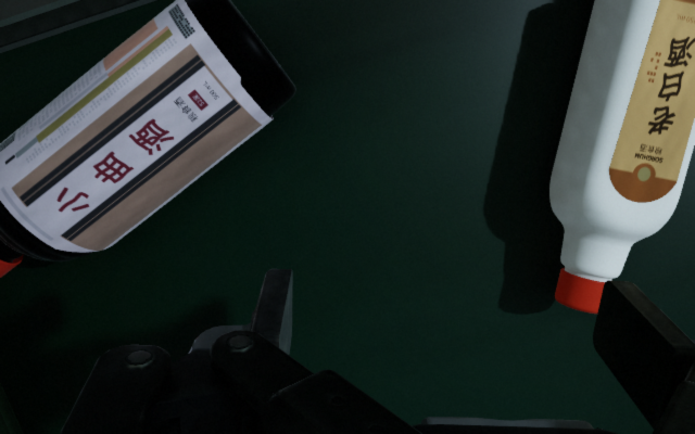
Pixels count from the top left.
Could you work out the distance between the point at (x=236, y=417) and the black bottle located at (x=177, y=92)?
18.7 cm.
Which is closer: the black bottle located at (x=177, y=92), the point at (x=7, y=255)?
The black bottle located at (x=177, y=92).
Does the point at (x=201, y=27) fall at a range of less than 10 cm from the camera?
Nope.
The point at (x=687, y=342) or the point at (x=610, y=232), which one's closer?
The point at (x=687, y=342).
Tell me: the point at (x=622, y=94) or the point at (x=236, y=417), which is nearer the camera?
The point at (x=236, y=417).
I want to know how far the point at (x=687, y=342) is from the point at (x=7, y=255).
31.2 cm.
Distance, the point at (x=610, y=232) to the point at (x=686, y=47)?
9.7 cm.
